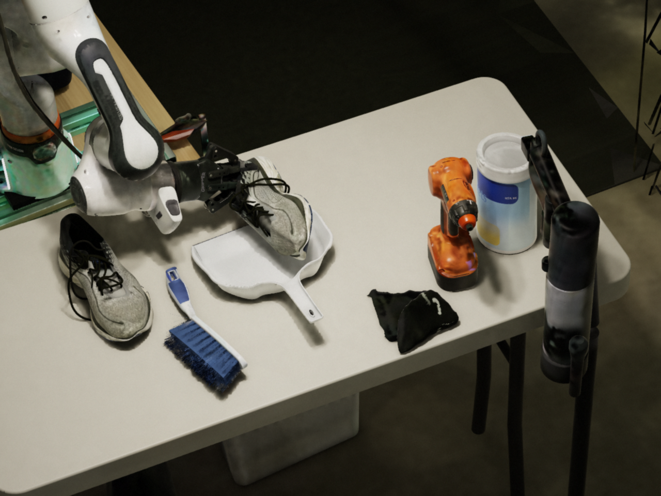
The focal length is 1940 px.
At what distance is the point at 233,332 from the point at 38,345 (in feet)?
1.15

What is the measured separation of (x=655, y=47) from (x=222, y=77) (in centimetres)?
123.9

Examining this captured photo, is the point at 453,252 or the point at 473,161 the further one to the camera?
the point at 473,161

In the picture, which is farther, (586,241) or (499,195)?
(499,195)

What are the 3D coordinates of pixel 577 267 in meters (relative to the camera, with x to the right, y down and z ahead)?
(0.414, 0.033, 3.256)

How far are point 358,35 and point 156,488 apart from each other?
1.72 meters

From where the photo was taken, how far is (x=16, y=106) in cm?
370.3

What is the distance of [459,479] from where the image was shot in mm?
4310

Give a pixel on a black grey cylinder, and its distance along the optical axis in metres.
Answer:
(565, 338), 3.402 metres

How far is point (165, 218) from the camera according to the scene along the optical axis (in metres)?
3.50

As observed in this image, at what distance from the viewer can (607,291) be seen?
11.599 ft

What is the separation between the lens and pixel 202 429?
3.35 meters

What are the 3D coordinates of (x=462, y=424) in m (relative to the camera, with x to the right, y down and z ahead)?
(0.301, 0.402, 4.412)

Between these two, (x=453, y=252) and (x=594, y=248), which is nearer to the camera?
(x=594, y=248)

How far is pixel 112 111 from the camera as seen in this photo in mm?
3338

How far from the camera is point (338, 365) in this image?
342.3 cm

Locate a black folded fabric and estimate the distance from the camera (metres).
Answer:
(426, 320), 3.445 metres

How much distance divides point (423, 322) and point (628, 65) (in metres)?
1.98

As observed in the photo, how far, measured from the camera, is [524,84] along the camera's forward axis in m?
5.16
